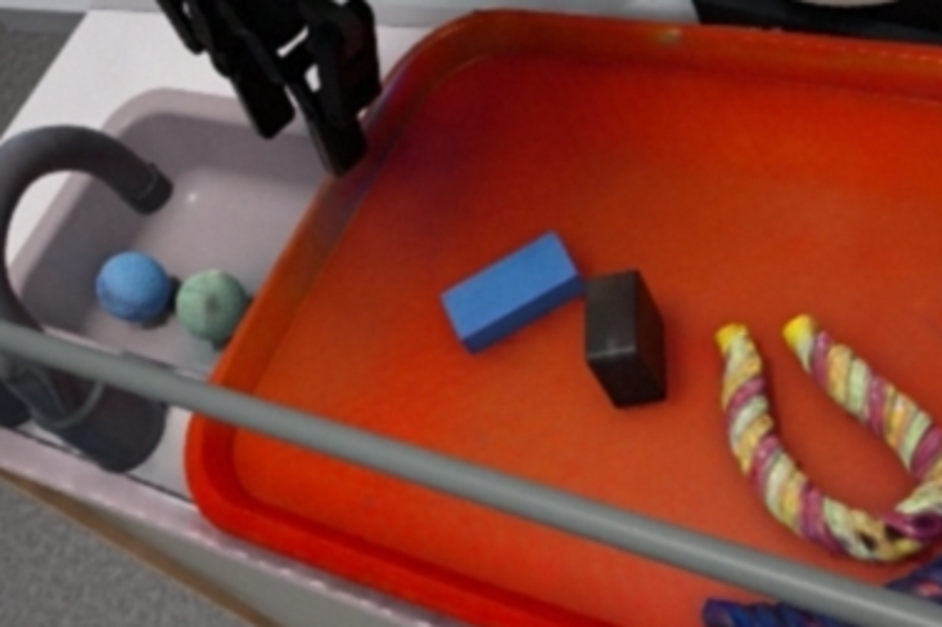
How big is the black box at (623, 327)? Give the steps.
True size ≈ 5.6 cm
Opposite edges: (620, 272), (628, 406)
Apparent size = √((628 - 620)² + (406 - 272)²) = 134 px
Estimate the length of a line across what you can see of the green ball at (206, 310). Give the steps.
True size ≈ 3.9 cm
Opposite edges: (188, 329), (237, 280)
Apparent size = √((237 - 188)² + (329 - 280)²) = 69 px
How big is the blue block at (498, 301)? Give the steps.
True size ≈ 6.1 cm
Opposite edges: (453, 327), (572, 259)
Apparent size = √((572 - 453)² + (327 - 259)²) = 137 px
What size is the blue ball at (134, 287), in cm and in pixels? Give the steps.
True size ≈ 3.9 cm
Opposite edges: (109, 262), (158, 312)
Apparent size = √((158 - 109)² + (312 - 262)²) = 70 px
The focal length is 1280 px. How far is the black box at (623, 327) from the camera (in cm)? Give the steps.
Depth = focal length · true size / apparent size = 1280 · 5.6 / 134 = 53.5 cm
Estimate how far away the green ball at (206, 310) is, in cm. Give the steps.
Depth = focal length · true size / apparent size = 1280 · 3.9 / 69 = 72.3 cm
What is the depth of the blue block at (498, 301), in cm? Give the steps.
Depth = focal length · true size / apparent size = 1280 · 6.1 / 137 = 57.0 cm
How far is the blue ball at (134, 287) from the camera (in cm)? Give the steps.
Depth = focal length · true size / apparent size = 1280 · 3.9 / 70 = 71.3 cm
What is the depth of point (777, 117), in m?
0.585
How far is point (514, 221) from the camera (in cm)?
61.2
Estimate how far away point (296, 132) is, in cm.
70.7
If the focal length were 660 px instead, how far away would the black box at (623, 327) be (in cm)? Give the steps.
Depth = focal length · true size / apparent size = 660 · 5.6 / 134 = 27.6 cm
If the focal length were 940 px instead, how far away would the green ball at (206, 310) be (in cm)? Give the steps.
Depth = focal length · true size / apparent size = 940 · 3.9 / 69 = 53.1 cm
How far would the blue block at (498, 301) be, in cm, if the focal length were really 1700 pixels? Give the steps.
Depth = focal length · true size / apparent size = 1700 · 6.1 / 137 = 75.7 cm
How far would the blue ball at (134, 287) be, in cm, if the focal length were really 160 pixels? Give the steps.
Depth = focal length · true size / apparent size = 160 · 3.9 / 70 = 8.9 cm
